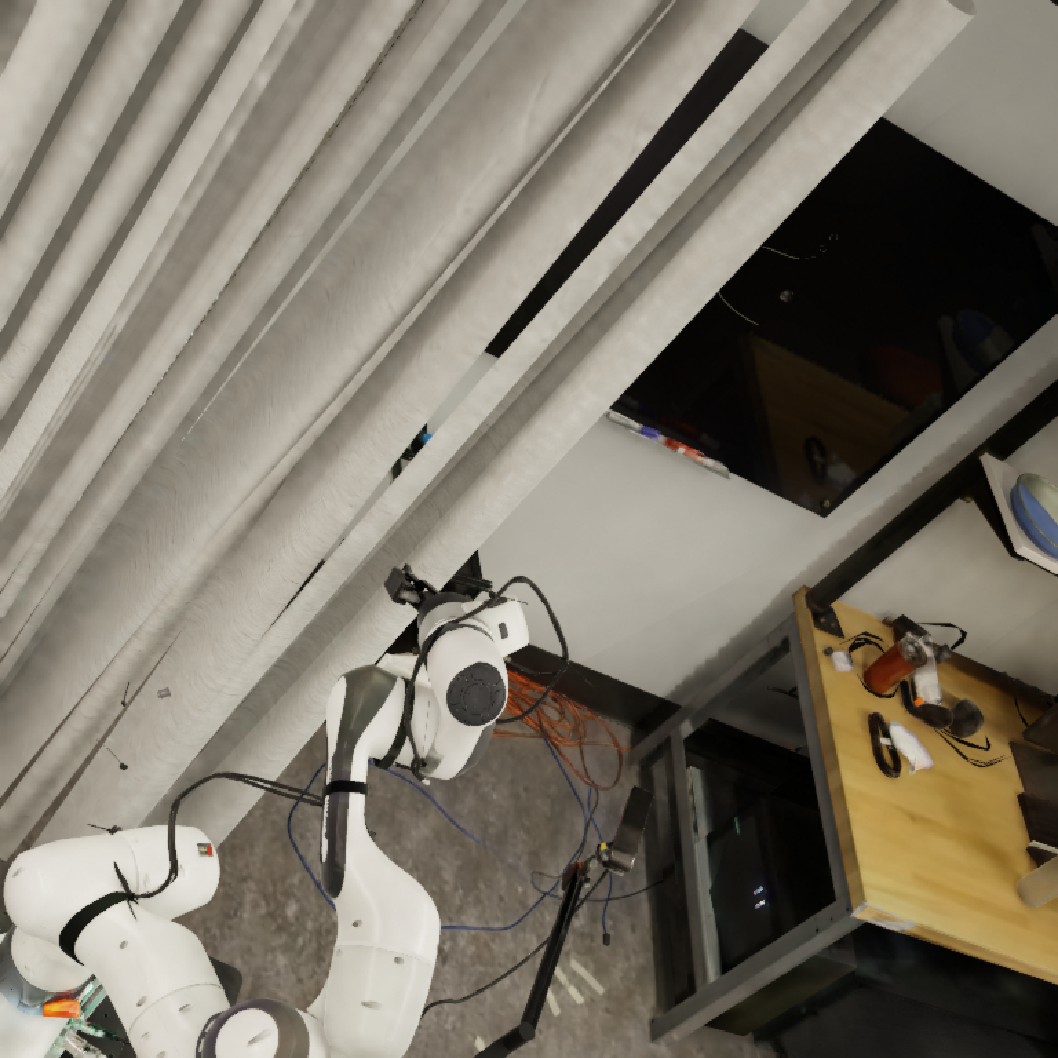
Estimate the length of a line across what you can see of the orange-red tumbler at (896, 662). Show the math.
Real span ≈ 16.5 cm
Endpoints: (866, 684), (921, 646)
Span in the image = sqrt((921 - 866)^2 + (684 - 646)^2) = 67 px
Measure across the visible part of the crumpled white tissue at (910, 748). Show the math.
Real span ≈ 12.8 cm
Endpoints: (896, 721), (921, 768)
Span in the image = sqrt((921 - 896)^2 + (768 - 721)^2) = 53 px
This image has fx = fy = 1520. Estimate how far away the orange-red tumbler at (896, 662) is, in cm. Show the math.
Depth = focal length * real span / span in the image = 1520 * 16.5 / 67 = 374.3 cm
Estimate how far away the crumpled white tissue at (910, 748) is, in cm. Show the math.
Depth = focal length * real span / span in the image = 1520 * 12.8 / 53 = 367.1 cm
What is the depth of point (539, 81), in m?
1.65
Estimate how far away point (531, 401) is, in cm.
195.7
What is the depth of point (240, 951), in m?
3.24
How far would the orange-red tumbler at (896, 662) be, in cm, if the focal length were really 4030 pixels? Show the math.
Depth = focal length * real span / span in the image = 4030 * 16.5 / 67 = 992.5 cm
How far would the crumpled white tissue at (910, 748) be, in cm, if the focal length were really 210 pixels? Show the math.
Depth = focal length * real span / span in the image = 210 * 12.8 / 53 = 50.7 cm
